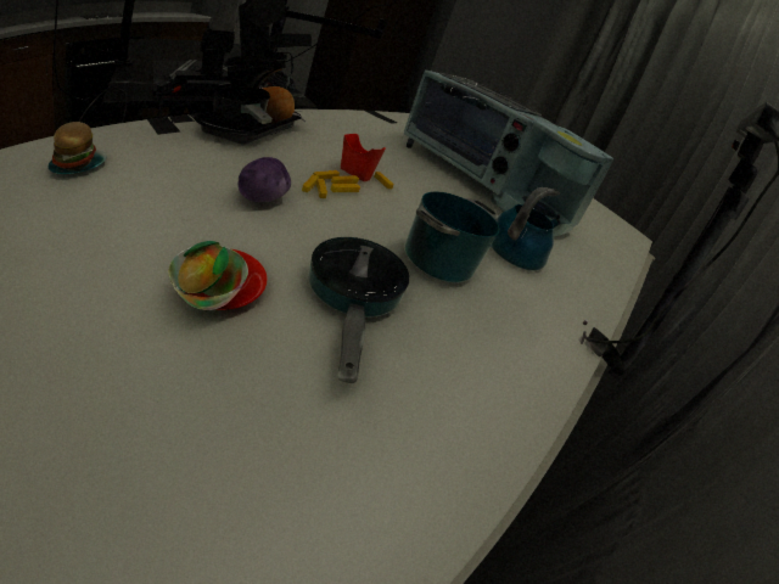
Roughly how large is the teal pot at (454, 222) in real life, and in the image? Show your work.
True span ≈ 10.6 cm
Edges: (412, 223), (487, 250)
Apparent span = √((487 − 412)² + (250 − 223)²) = 80 px
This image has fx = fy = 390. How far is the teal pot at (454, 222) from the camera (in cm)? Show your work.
Depth = focal length × true span ÷ apparent span = 390 × 10.6 ÷ 80 = 51.7 cm
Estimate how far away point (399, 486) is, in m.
0.281
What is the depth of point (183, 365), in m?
0.300
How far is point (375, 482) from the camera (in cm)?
27.8
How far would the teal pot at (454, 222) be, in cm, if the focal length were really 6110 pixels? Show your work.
Depth = focal length × true span ÷ apparent span = 6110 × 10.6 ÷ 80 = 809.6 cm
